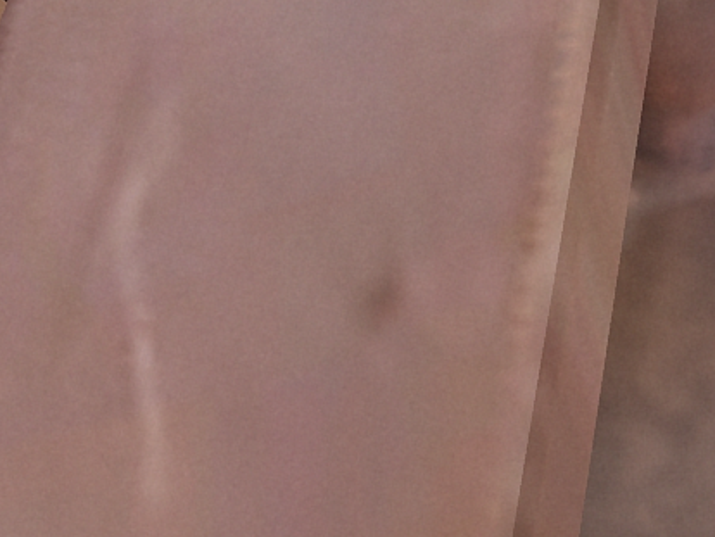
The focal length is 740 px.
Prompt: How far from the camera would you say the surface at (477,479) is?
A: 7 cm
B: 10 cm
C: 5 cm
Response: B

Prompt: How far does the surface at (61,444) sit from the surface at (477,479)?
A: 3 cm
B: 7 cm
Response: B

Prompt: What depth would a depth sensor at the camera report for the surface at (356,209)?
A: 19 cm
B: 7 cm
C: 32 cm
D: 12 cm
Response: D

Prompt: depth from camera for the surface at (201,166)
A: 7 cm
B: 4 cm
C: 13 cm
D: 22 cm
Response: C

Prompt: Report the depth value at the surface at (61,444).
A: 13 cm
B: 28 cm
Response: A

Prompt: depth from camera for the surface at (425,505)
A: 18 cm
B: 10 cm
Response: B

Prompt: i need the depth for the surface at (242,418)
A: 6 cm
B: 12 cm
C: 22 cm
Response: B

